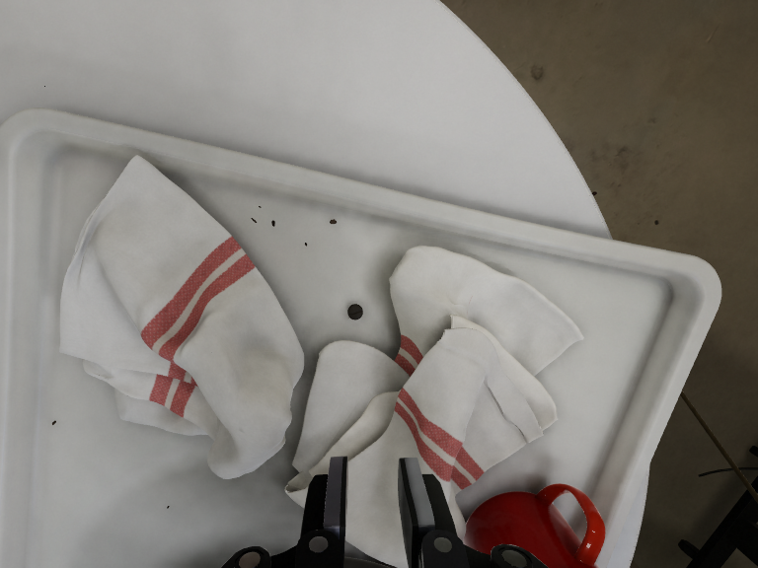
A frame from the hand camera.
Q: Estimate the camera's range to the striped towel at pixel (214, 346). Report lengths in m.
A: around 0.205 meters
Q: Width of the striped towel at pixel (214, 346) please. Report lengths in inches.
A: around 6.2 inches
